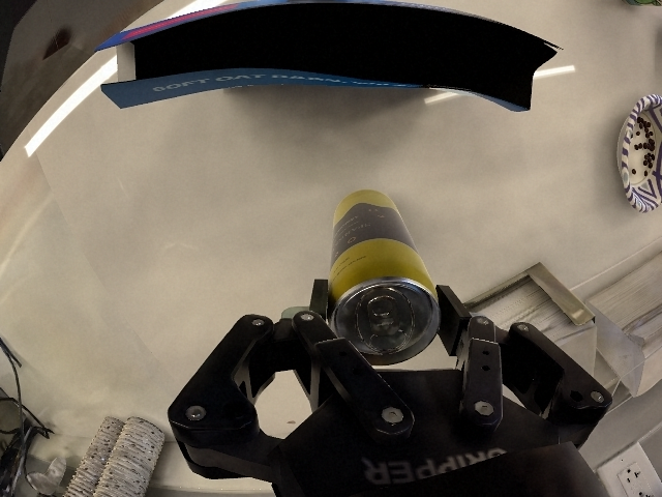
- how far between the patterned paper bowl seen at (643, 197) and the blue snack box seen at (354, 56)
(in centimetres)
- Around 40.0 cm.
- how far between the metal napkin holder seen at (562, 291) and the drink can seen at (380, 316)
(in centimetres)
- Around 25.3 cm.
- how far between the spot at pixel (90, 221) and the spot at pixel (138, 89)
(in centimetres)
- Around 28.3 cm.
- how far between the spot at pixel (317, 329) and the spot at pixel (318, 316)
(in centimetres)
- Around 1.0 cm.
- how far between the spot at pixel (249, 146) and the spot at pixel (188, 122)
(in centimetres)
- Around 6.6 cm.
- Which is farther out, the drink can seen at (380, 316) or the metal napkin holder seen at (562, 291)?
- The metal napkin holder.
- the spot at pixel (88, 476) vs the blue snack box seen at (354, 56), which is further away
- The spot at pixel (88, 476).
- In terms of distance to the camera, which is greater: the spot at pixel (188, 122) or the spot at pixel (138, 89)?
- The spot at pixel (188, 122).
